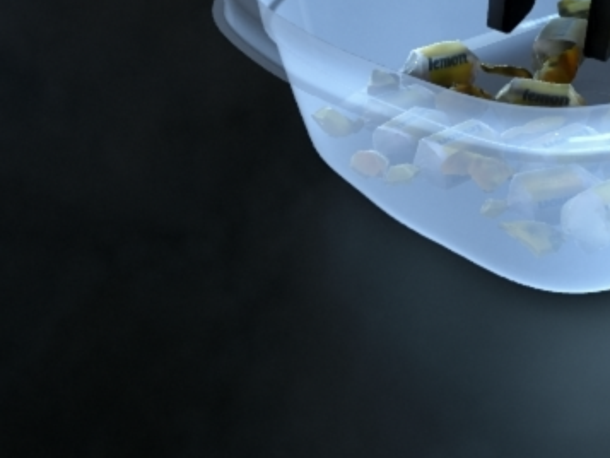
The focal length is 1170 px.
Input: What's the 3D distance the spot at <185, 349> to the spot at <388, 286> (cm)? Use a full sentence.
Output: The actual distance between the spot at <185, 349> and the spot at <388, 286> is close to 5.3 centimetres.
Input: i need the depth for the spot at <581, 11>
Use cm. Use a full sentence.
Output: From the viewpoint of this photo, the spot at <581, 11> is 38.6 centimetres away.
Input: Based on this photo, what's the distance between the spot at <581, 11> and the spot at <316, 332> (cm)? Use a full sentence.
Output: Between the spot at <581, 11> and the spot at <316, 332>, the distance is 16.5 centimetres.
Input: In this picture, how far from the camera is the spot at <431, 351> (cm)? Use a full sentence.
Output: From the look of it, the spot at <431, 351> is 27.1 centimetres from the camera.
